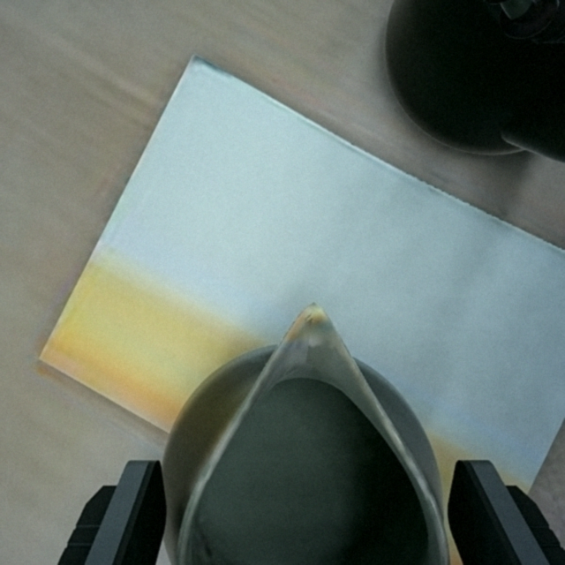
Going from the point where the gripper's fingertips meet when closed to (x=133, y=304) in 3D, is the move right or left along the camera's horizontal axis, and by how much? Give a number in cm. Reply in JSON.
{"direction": "left", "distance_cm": 7.0}

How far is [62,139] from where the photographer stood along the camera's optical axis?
204mm

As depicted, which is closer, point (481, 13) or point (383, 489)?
point (481, 13)

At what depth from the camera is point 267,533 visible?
0.161 m

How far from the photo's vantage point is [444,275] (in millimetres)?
193

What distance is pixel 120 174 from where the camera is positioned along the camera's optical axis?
0.665 ft

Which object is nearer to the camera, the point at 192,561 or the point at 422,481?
the point at 422,481

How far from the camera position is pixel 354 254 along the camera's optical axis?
0.638 ft

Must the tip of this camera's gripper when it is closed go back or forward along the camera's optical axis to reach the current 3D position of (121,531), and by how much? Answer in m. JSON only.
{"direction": "back", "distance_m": 0.024}

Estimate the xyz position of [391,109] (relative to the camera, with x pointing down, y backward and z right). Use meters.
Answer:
(-0.077, -0.203, 0.049)

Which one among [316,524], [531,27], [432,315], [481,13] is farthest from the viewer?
[432,315]

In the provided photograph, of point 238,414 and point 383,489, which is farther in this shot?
point 383,489

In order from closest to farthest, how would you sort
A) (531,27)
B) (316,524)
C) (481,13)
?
(531,27), (481,13), (316,524)

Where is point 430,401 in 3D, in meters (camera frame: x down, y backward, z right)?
(0.050, -0.191, 0.062)

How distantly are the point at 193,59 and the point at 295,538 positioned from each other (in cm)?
19.7

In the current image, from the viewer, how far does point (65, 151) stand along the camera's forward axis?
20.4 centimetres

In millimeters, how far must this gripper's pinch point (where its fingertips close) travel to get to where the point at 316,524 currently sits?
62

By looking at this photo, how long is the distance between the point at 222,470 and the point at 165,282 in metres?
0.080

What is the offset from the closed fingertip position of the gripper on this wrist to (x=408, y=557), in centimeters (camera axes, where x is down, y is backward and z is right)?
(3.7, -3.1, 3.4)

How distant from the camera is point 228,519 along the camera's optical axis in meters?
0.161

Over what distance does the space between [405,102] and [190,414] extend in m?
0.148

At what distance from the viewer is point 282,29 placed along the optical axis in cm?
20.5

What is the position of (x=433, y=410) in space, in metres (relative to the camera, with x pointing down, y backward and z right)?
(0.054, -0.191, 0.063)

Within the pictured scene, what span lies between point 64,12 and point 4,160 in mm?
73

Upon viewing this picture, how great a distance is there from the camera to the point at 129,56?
20.6 cm

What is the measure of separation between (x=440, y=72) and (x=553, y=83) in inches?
1.43

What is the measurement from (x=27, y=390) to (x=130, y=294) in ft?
0.204
